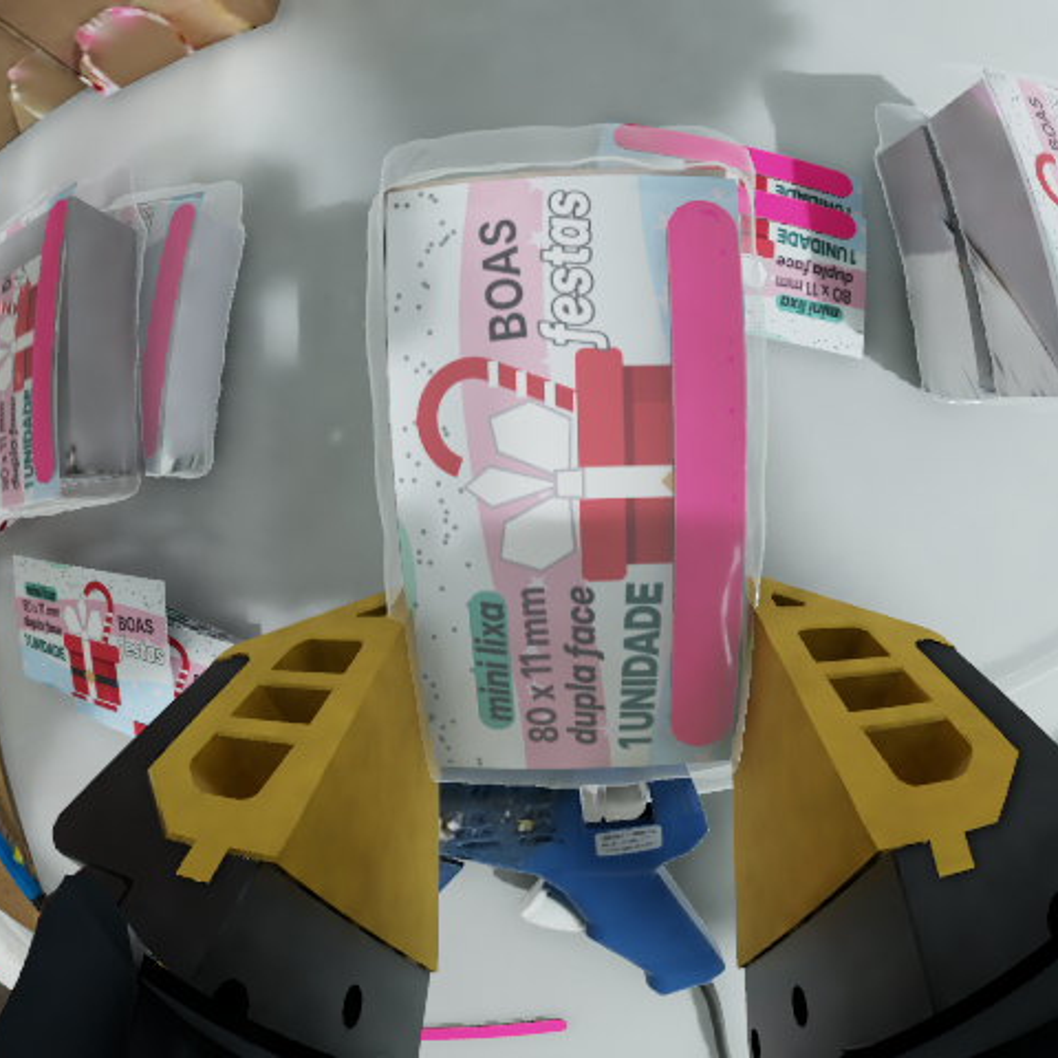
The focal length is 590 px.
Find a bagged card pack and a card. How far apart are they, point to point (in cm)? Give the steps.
Bagged card pack: pixel (521, 523), depth ≈ 7.6 cm
Card: pixel (91, 622), depth ≈ 15.7 cm
Gap in the image plane ≈ 16.7 cm
Depth gap = 15.7 - 7.6 = 8.1 cm
Total distance = sqrt(gap in the image plane^2 + depth gap^2) = sqrt(16.7^2 + 8.1^2) = 18.6 cm
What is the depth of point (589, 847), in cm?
15.4
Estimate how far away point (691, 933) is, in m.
0.163
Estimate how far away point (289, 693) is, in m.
0.064
